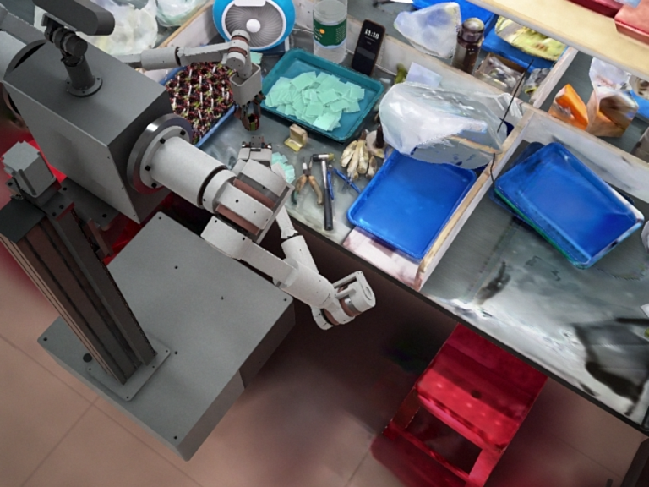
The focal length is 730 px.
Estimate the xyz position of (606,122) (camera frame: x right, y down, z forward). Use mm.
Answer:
(802, -345, 2083)

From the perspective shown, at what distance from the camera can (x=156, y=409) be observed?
210.8cm

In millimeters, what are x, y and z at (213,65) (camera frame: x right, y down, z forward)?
(-336, -538, 2214)

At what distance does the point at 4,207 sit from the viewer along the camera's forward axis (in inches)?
55.91

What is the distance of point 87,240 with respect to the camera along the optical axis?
60.24 inches

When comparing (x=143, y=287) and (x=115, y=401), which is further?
(x=143, y=287)

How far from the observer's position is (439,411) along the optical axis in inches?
80.32

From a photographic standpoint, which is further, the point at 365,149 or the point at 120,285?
the point at 120,285

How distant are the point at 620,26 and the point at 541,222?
0.586 meters

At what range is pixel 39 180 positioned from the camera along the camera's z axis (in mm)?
1365

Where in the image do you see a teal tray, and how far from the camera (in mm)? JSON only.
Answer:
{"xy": [302, 62], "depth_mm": 2264}

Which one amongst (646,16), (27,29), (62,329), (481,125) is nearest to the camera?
(646,16)

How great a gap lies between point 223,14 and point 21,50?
0.832 m

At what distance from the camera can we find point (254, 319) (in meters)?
2.244

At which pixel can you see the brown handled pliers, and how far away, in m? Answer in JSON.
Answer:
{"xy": [292, 198], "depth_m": 2.010}

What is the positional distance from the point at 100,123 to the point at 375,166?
91.7 centimetres

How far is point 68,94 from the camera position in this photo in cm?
136.2

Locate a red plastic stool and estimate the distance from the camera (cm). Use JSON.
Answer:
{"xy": [466, 382], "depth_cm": 205.0}

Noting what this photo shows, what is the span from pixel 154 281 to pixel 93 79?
1039 millimetres

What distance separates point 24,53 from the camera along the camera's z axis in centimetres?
142.5
